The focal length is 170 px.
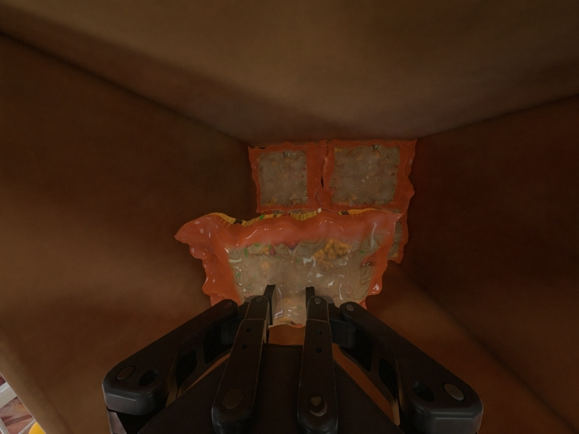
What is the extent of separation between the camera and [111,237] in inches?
4.04

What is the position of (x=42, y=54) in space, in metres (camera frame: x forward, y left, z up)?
(0.076, 0.110, 0.072)

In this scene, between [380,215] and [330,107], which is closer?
[380,215]

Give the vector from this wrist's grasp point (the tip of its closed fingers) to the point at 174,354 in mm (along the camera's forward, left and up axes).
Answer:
(-80, 52, 2)

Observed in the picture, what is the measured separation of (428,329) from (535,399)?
7.2 cm

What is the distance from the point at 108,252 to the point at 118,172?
49mm

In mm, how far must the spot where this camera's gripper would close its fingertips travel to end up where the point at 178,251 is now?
108

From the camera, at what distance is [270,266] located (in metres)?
0.129

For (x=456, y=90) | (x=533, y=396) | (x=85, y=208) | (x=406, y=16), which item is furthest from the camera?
(x=533, y=396)

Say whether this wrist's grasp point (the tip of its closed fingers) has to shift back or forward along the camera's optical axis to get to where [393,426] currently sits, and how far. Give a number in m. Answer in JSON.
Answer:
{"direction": "back", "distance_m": 0.103}

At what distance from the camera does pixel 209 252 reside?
13.4 cm

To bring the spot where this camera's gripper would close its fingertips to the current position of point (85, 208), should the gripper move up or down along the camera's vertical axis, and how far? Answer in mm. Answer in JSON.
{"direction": "up", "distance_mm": 65}

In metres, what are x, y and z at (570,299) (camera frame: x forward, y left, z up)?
(0.118, -0.194, -0.057)

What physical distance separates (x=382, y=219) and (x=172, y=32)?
0.143 meters

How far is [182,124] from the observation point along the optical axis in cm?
16.0

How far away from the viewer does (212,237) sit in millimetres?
129

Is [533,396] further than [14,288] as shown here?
Yes

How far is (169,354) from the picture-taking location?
72 millimetres

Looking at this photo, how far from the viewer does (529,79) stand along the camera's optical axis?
0.097 m

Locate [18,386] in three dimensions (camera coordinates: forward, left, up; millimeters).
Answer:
(70, 112, -70)

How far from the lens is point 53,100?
79 mm

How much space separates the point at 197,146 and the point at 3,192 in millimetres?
134

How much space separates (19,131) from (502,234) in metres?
0.328

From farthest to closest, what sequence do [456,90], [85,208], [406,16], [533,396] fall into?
1. [533,396]
2. [456,90]
3. [85,208]
4. [406,16]

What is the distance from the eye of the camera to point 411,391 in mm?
57

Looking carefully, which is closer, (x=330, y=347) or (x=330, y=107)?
(x=330, y=347)

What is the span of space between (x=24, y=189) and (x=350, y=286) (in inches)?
7.19
